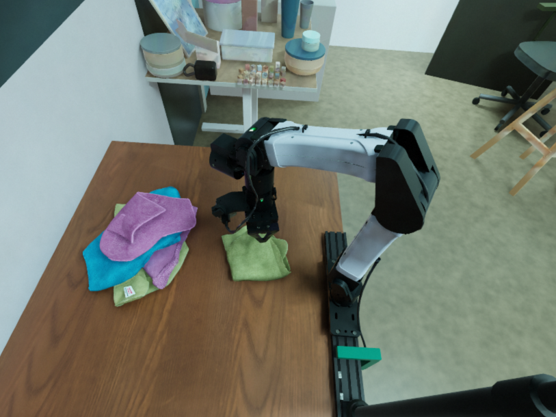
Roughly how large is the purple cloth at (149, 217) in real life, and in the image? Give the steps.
Actual span ≈ 25.8 cm
Edges: (99, 244), (187, 198)
Apparent span = √((187 − 99)² + (244 − 198)²) = 99 px
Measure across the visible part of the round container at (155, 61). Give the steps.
Actual span ≈ 15.8 cm
Edges: (145, 60), (183, 55)
Apparent span = √((183 − 145)² + (60 − 55)²) = 38 px
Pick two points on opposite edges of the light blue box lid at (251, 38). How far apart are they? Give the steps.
Actual span ≈ 24.5 cm
Edges: (220, 37), (274, 40)
Apparent span = √((274 − 220)² + (40 − 37)²) = 54 px
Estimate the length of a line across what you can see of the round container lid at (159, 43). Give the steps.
Actual span ≈ 16.3 cm
Edges: (140, 43), (181, 43)
Apparent span = 181 − 140 = 41 px
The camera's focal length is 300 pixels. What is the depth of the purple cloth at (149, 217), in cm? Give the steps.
Depth = focal length × actual span ÷ apparent span = 300 × 25.8 ÷ 99 = 78.2 cm
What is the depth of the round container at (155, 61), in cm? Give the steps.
Depth = focal length × actual span ÷ apparent span = 300 × 15.8 ÷ 38 = 124.7 cm
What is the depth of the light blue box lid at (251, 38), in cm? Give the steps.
Depth = focal length × actual span ÷ apparent span = 300 × 24.5 ÷ 54 = 136.1 cm
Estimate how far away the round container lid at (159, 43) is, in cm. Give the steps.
Depth = focal length × actual span ÷ apparent span = 300 × 16.3 ÷ 41 = 119.3 cm
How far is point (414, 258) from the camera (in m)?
1.718
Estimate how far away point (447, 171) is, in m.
2.136
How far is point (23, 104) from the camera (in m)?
0.675
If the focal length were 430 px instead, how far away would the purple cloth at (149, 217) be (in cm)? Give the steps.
Depth = focal length × actual span ÷ apparent span = 430 × 25.8 ÷ 99 = 112.1 cm
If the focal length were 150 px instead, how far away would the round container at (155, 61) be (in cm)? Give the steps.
Depth = focal length × actual span ÷ apparent span = 150 × 15.8 ÷ 38 = 62.4 cm
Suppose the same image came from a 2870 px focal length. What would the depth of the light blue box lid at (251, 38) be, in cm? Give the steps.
Depth = focal length × actual span ÷ apparent span = 2870 × 24.5 ÷ 54 = 1302.1 cm
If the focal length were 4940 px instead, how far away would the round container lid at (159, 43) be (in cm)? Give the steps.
Depth = focal length × actual span ÷ apparent span = 4940 × 16.3 ÷ 41 = 1964.0 cm
